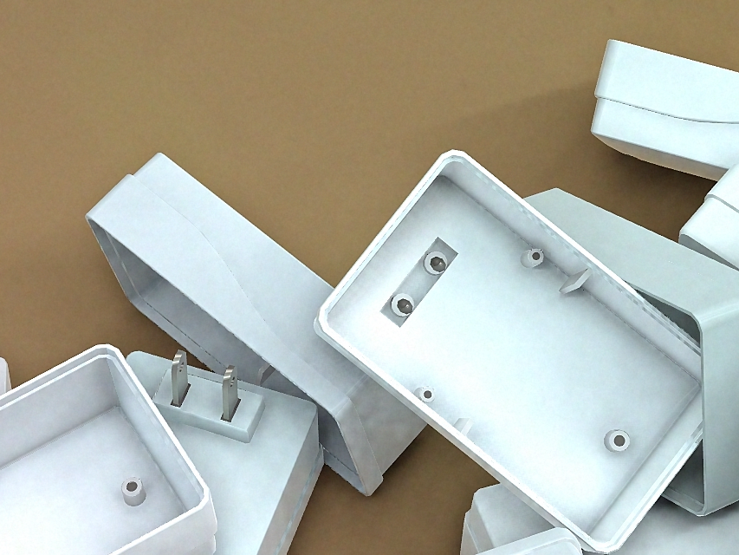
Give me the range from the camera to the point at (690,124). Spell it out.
Seven hundred fifty millimetres.
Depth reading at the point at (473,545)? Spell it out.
Seven hundred eight millimetres.
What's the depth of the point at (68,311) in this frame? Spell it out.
Seven hundred sixty-five millimetres.
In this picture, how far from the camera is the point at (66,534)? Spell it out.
Six hundred ninety millimetres.
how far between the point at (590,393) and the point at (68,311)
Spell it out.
One hundred forty-seven millimetres.
